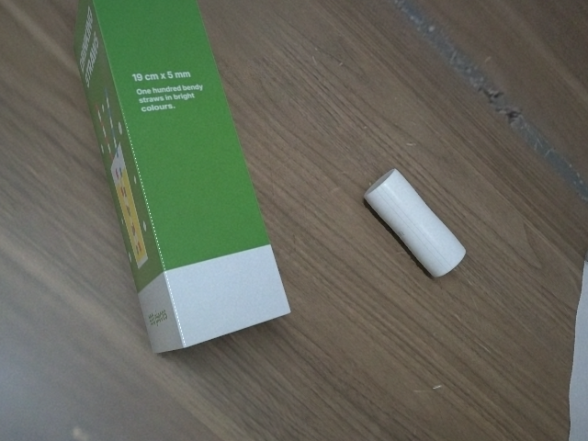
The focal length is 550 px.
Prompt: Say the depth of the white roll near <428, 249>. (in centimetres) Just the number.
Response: 38.4

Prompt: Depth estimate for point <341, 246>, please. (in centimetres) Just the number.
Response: 38.3

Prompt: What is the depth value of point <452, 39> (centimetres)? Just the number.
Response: 48.4

